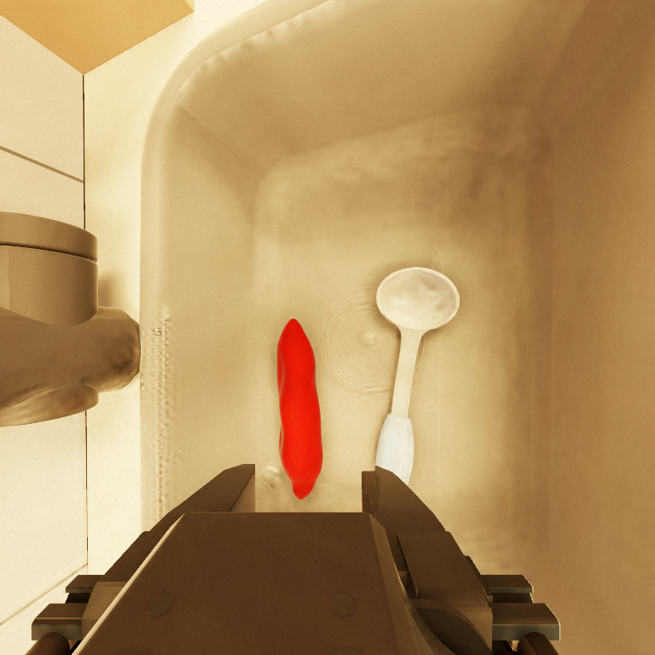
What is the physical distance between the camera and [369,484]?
0.082 meters

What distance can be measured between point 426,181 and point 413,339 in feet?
0.277

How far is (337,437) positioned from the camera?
0.521 ft

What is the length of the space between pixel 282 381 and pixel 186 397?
0.048m

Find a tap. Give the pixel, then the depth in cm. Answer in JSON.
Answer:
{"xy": [58, 237], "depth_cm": 9.1}

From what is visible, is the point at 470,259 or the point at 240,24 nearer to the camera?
the point at 240,24

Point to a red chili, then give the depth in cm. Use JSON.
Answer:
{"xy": [292, 398], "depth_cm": 14.1}

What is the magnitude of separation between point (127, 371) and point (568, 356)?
0.175m

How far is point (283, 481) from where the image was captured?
172 mm

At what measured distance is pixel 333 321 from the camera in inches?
6.26

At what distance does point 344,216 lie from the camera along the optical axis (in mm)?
156

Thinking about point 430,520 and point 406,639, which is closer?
point 406,639

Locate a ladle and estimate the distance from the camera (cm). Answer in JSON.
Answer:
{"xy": [412, 287], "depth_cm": 13.7}

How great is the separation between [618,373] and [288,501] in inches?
6.79

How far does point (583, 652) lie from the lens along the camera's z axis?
0.084 m

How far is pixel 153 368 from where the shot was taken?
0.367 feet

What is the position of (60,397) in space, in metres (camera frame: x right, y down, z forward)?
(-0.093, 0.024, 0.091)

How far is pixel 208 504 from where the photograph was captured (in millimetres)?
71

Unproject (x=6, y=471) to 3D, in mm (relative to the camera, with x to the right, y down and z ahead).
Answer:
(-135, 61, 111)

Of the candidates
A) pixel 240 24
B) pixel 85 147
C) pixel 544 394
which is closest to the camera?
pixel 240 24
